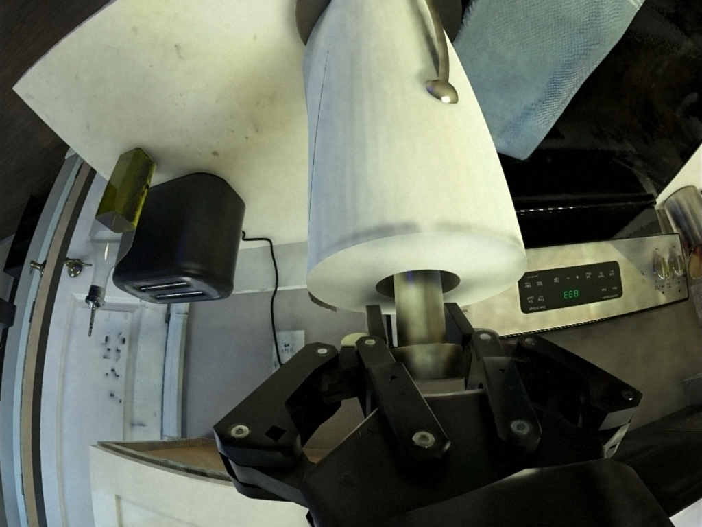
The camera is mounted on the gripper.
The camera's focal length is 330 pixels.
From where the camera sits, does the olive oil bottle at (103, 234) lie nearer than the spot at (258, 416)?
A: Yes
B: No
B
From where the camera sits, does the door at (34, 338) lie nearer than the spot at (343, 52)?
A: No
B: Yes
A
From where the camera sits, does the black toaster at (162, 256) lie nearer than the spot at (249, 213)?
A: No
B: Yes
B
From where the camera sits, does the spot at (362, 431) lie nearer than the spot at (173, 469)?
A: Yes
B: No
A
From where the camera sits, does the spot at (530, 280) lie nearer than the spot at (232, 463)?
A: Yes
B: No
B
